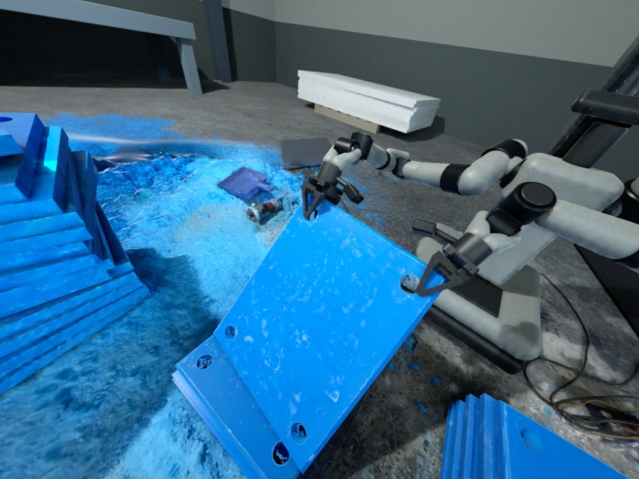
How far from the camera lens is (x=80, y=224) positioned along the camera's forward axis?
46.4cm

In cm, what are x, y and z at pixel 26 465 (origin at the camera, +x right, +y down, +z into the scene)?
(-62.3, 48.5, 48.8)

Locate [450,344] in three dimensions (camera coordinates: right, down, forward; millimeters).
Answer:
(507, 399, 772)

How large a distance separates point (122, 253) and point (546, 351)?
151.2cm

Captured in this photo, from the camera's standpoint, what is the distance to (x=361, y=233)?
47.1 centimetres

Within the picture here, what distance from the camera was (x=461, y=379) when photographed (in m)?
0.68

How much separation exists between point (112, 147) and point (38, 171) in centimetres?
141.7

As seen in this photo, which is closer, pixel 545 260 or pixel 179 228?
pixel 179 228

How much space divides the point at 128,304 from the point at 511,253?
121.8 centimetres

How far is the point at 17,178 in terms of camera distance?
406 millimetres

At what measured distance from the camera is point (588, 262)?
48.18 inches

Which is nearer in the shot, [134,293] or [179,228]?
[134,293]

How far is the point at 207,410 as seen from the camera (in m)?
0.53

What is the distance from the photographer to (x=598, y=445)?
1.872 feet

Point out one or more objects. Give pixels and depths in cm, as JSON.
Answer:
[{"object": "blue plastic plate", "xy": [305, 310], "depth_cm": 49.5}]

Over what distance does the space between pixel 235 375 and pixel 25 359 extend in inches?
18.78

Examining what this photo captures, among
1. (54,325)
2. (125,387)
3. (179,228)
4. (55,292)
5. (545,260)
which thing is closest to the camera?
(55,292)

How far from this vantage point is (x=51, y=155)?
1.724 feet
